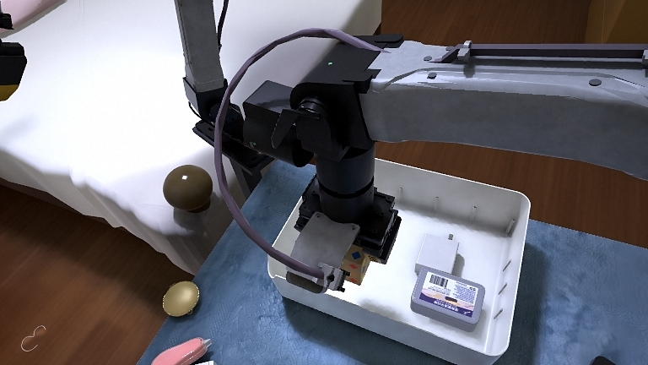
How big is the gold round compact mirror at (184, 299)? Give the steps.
Physical size ≈ 5.6 cm
Opposite edges: (163, 299), (198, 299)
Size in pixels = 198 - 163 = 35 px
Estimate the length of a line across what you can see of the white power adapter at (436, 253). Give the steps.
Physical size ≈ 5.5 cm
Opposite edges: (418, 253), (456, 254)
Size in pixels = √((456 - 418)² + (254 - 253)²) = 38 px
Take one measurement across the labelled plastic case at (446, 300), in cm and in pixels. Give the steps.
Physical size ≈ 6.6 cm
Opposite edges: (440, 321), (455, 276)
Size in pixels = √((455 - 440)² + (321 - 276)²) = 47 px
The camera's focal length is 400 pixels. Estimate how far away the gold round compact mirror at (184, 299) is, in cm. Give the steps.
Depth = focal length × physical size / size in pixels = 400 × 5.6 / 35 = 64.0 cm
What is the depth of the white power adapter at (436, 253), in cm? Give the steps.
Depth = focal length × physical size / size in pixels = 400 × 5.5 / 38 = 57.9 cm
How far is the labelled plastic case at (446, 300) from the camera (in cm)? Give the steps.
Depth = focal length × physical size / size in pixels = 400 × 6.6 / 47 = 56.2 cm
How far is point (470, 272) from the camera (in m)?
0.605
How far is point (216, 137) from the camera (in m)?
0.347
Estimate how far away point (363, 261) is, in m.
0.476
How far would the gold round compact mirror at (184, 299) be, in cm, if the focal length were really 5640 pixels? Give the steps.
Depth = focal length × physical size / size in pixels = 5640 × 5.6 / 35 = 902.4 cm
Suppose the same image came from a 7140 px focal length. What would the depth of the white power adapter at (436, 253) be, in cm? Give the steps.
Depth = focal length × physical size / size in pixels = 7140 × 5.5 / 38 = 1033.4 cm
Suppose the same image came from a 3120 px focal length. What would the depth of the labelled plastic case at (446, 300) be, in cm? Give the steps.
Depth = focal length × physical size / size in pixels = 3120 × 6.6 / 47 = 438.1 cm
